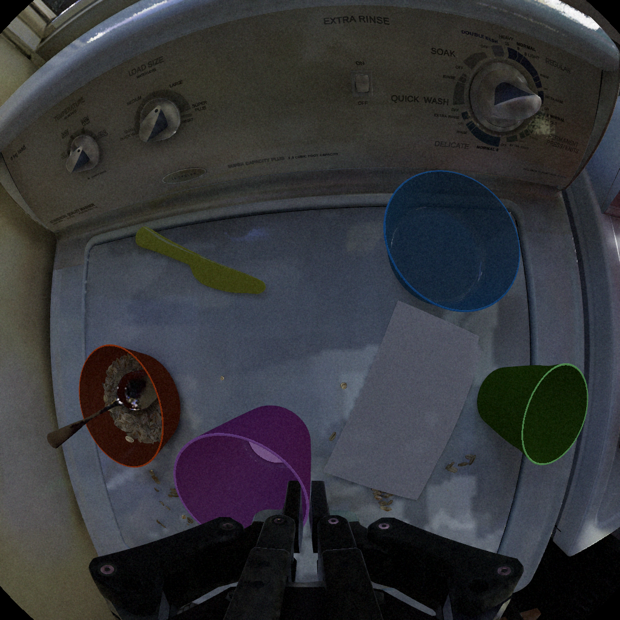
How far laterally do the gripper fingers have to travel to be aligned with the washer load size knob at (163, 117)?
11.3 cm to the left

Along the gripper's pointing direction, would the metal spoon lie beyond a 4.8 cm advance?
yes

can u tell if the yellow plastic knife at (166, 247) is left or right of gripper
left

Could you work out how far sideways the hand needs to shift to line up with the green cup at (514, 399)?
14.8 cm to the right

